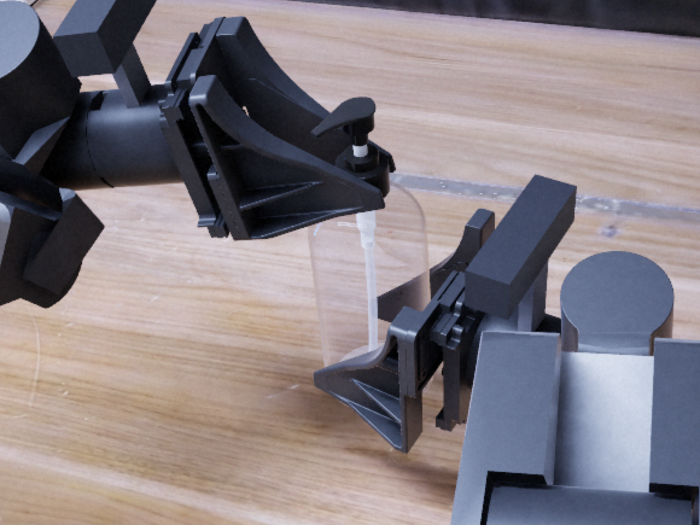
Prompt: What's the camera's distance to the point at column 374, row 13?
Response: Approx. 1.290 metres.

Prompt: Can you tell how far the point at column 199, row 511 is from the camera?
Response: Approx. 0.830 metres.

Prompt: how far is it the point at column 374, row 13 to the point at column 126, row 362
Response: Approx. 0.509 metres.

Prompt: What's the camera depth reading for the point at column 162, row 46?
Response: Approx. 1.291 metres.

